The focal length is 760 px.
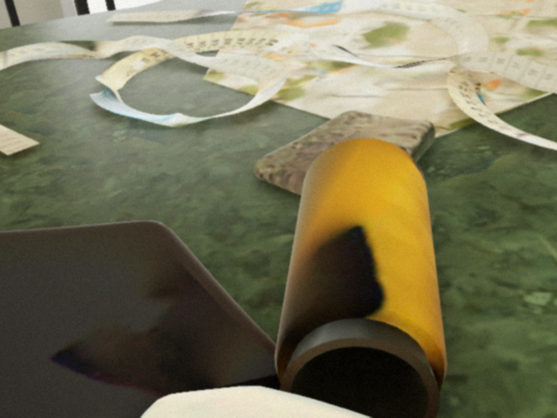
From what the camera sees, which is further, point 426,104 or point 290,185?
point 426,104

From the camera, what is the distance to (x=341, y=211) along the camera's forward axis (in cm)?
25.0

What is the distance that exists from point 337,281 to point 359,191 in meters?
0.051

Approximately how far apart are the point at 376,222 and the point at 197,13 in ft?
1.473

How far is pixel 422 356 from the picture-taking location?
0.204 meters

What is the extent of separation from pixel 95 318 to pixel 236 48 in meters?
0.343

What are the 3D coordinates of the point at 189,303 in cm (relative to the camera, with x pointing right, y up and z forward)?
(-3.0, -3.2, 25.9)

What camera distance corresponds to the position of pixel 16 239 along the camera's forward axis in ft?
0.981

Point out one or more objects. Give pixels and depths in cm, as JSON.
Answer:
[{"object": "ochre thread spool", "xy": [354, 326], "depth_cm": 20.4}]

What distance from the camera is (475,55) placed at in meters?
0.454

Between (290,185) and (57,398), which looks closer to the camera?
(57,398)

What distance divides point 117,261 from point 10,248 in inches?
1.82

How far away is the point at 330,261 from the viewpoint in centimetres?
22.7

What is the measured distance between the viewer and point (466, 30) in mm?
526

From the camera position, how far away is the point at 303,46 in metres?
0.538

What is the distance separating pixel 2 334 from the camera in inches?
10.01

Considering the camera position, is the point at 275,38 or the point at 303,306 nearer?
the point at 303,306

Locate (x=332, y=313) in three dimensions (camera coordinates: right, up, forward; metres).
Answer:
(0.015, -0.029, 0.209)
